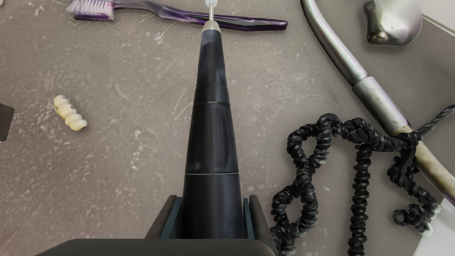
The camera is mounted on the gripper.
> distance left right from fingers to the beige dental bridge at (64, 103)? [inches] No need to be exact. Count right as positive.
-5
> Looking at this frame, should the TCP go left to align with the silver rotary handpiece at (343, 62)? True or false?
False
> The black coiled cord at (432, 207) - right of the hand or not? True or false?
True
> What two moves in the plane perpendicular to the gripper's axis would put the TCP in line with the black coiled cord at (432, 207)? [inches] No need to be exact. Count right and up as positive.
(6, -1)
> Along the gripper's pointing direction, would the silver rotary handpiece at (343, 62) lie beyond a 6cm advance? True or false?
True
